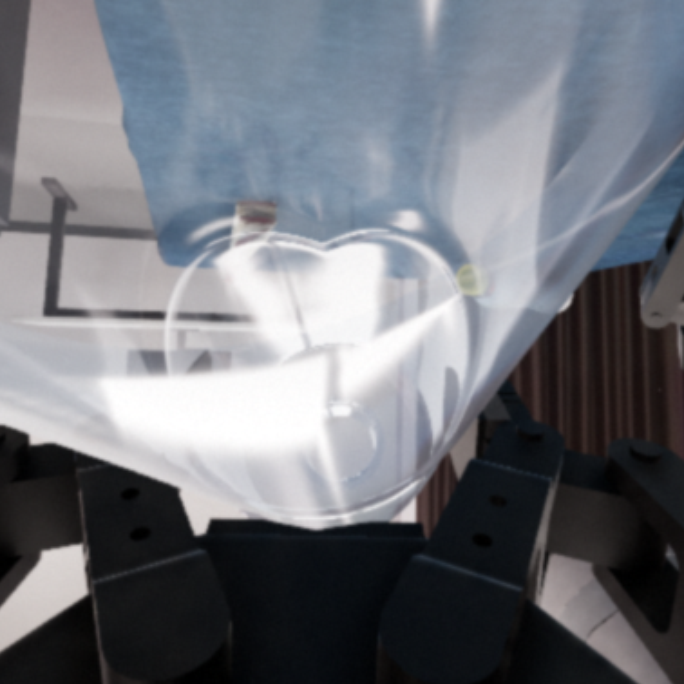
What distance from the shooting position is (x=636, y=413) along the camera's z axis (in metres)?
1.063

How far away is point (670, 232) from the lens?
273 mm

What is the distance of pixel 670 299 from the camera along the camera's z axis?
27.2 cm

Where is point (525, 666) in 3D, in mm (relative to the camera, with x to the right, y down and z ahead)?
(20, 33, 71)

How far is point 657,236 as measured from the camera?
61.0 centimetres

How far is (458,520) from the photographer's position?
0.083 m

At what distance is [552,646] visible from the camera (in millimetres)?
73

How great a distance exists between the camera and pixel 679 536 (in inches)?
3.63

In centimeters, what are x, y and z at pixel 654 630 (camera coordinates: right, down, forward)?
(4.8, 4.3, 10.0)

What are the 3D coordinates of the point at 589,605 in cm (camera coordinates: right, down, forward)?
(12.6, 12.9, 33.2)

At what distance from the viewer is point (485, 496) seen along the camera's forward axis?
8.8cm

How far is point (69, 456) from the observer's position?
0.114 metres

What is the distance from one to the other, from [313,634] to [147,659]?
21 millimetres
